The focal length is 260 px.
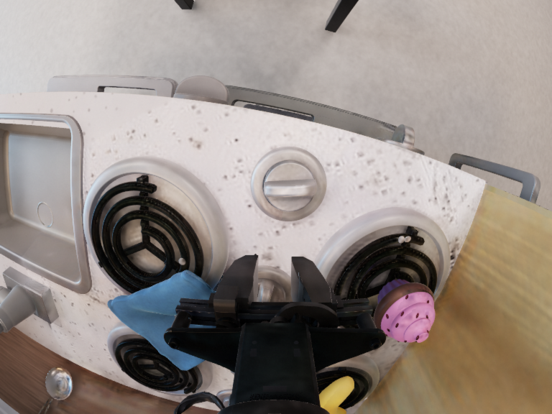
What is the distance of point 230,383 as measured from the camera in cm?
25.7

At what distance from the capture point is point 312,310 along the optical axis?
0.341 ft

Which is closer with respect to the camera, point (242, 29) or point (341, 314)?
point (341, 314)

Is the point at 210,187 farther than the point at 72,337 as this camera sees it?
No

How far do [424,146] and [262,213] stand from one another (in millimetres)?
798

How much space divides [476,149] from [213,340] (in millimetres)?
1070

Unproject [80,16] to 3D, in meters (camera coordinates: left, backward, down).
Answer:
(0.743, -0.585, -0.721)

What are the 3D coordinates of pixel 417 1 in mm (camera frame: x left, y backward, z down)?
(-490, -598, -715)

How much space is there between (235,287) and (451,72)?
38.99 inches

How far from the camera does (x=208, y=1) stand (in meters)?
0.61

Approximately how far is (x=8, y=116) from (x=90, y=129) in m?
0.13

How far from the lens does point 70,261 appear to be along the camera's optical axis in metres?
0.23

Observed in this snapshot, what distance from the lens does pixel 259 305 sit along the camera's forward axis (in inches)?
4.81

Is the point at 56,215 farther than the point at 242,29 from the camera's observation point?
No

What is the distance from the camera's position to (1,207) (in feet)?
0.78

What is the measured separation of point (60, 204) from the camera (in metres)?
0.26

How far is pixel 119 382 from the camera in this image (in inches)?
10.69
